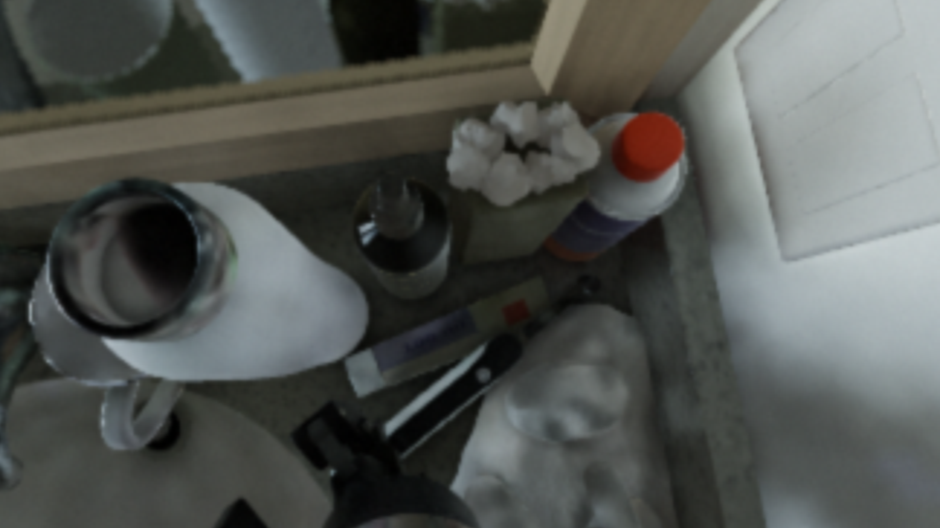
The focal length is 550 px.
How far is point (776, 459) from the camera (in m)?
0.29
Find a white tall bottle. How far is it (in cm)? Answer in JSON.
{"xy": [230, 282], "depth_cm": 17.3}
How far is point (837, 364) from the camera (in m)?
0.24
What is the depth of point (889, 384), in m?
0.21
